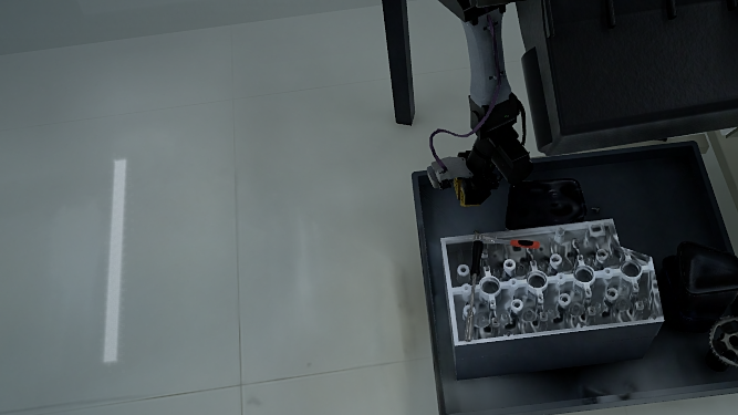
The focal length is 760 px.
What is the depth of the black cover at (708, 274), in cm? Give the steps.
True size ≈ 12.2 cm
Edge pixels: (705, 245), (713, 307)
Apparent size = √((713 − 705)² + (307 − 245)²) = 63 px
Distance = focal length × true size / apparent size = 760 × 12.2 / 63 = 147.2 cm
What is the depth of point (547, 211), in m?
1.609
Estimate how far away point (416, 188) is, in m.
1.701
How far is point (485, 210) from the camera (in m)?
1.714
